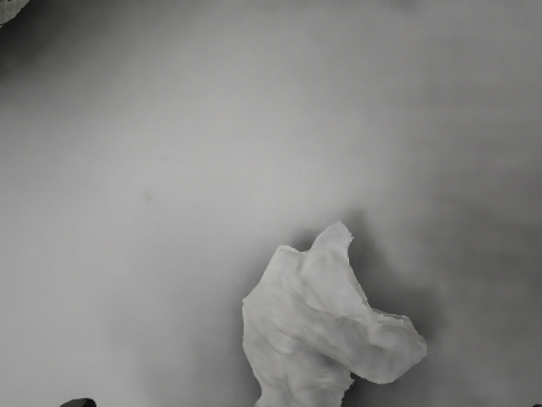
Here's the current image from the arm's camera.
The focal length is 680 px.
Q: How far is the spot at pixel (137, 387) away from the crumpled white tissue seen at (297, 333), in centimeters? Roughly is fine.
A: Around 5 centimeters
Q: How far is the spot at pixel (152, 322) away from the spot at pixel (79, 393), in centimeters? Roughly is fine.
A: Around 3 centimeters
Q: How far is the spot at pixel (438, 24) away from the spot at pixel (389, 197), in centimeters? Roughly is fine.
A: Around 4 centimeters
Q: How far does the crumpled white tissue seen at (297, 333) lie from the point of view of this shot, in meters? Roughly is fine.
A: Around 0.15 meters
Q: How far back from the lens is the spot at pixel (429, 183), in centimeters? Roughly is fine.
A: Around 16 centimeters
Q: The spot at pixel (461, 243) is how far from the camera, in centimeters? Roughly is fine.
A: Around 16 centimeters
